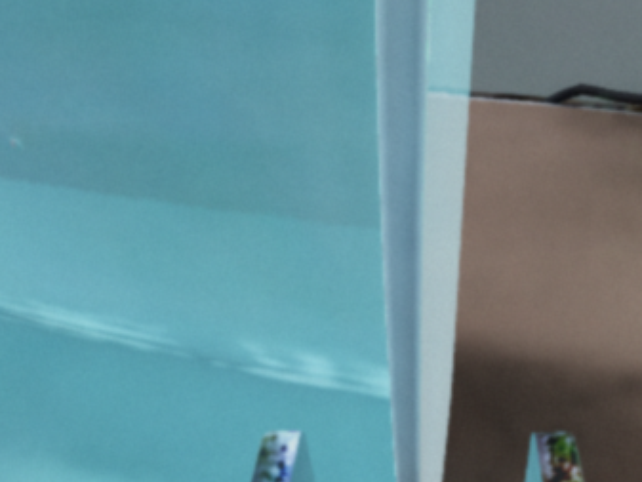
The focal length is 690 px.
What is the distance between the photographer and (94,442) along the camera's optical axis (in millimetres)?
267

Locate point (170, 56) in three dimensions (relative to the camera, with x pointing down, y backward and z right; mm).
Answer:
(-49, -180, -42)

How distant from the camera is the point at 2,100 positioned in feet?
0.69

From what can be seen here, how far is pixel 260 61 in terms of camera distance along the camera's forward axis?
6.82 inches

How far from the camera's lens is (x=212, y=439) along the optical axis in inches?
10.33

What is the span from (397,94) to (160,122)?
15.8 cm

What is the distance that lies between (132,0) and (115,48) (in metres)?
0.02

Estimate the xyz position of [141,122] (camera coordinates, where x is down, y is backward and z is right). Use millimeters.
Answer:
(-35, -200, -54)

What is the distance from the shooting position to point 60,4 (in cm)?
17.7

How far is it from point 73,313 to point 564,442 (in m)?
0.25

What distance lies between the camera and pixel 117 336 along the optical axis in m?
0.30

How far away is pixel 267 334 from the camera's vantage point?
0.26 m

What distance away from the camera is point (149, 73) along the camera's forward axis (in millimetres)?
186

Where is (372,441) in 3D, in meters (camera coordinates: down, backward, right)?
(0.076, -0.253, 0.018)

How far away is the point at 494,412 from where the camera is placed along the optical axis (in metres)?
0.29
